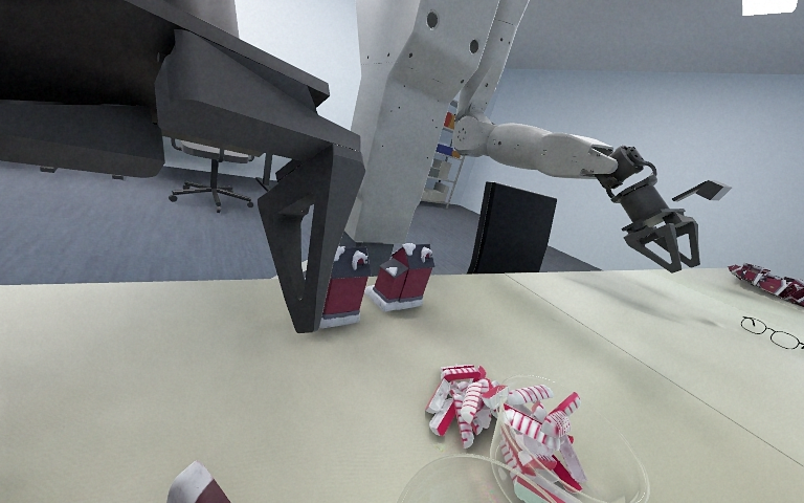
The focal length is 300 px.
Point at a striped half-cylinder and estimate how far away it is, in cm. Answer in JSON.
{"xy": [470, 412], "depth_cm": 30.6}
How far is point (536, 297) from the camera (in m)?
0.747
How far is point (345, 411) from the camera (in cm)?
30.3
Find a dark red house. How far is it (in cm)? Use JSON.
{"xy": [392, 282], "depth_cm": 47.7}
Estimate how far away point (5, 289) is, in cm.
32.5
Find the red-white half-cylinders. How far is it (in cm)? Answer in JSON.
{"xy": [433, 401], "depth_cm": 33.2}
